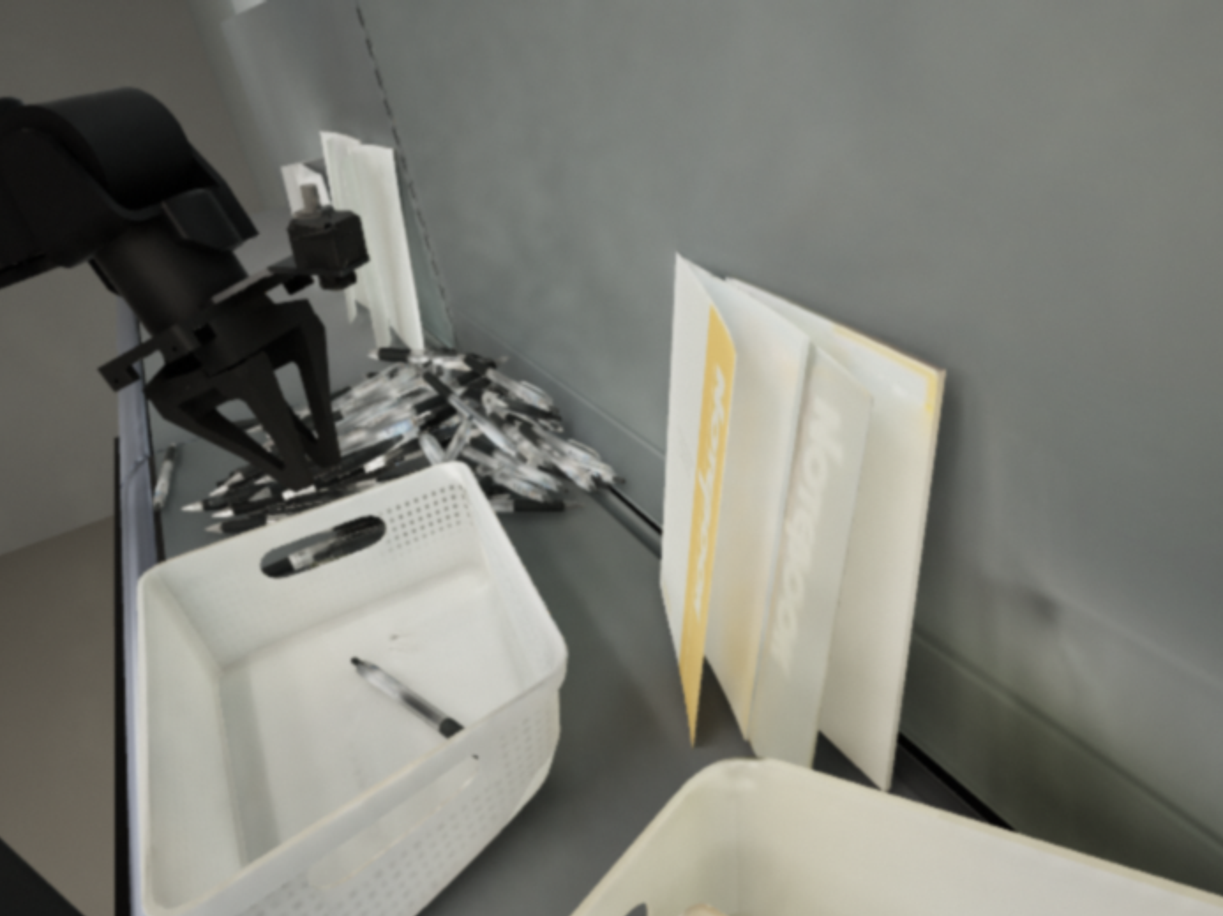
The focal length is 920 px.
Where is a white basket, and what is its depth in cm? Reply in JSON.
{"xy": [262, 758], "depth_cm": 47.0}
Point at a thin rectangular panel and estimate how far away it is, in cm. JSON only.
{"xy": [383, 202], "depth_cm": 94.9}
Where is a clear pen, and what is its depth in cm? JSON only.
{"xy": [440, 720], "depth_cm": 45.8}
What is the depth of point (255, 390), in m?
0.445
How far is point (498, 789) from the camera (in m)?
0.385
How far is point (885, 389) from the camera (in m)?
0.326
